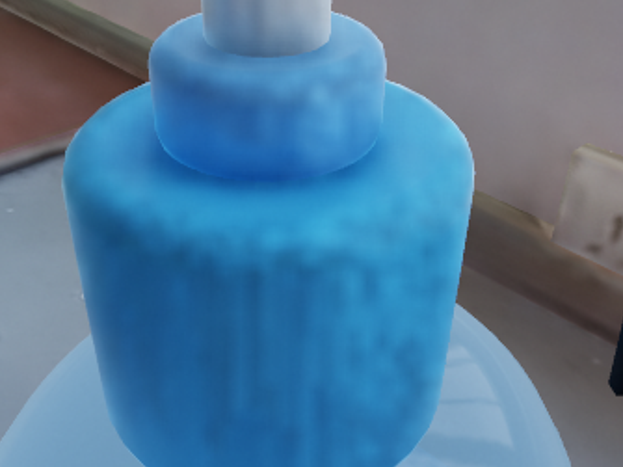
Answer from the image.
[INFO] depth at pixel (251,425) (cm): 6.0
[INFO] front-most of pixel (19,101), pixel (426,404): pixel (426,404)
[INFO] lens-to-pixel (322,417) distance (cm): 6.0
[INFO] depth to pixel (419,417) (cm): 6.9
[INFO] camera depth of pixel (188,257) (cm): 5.2
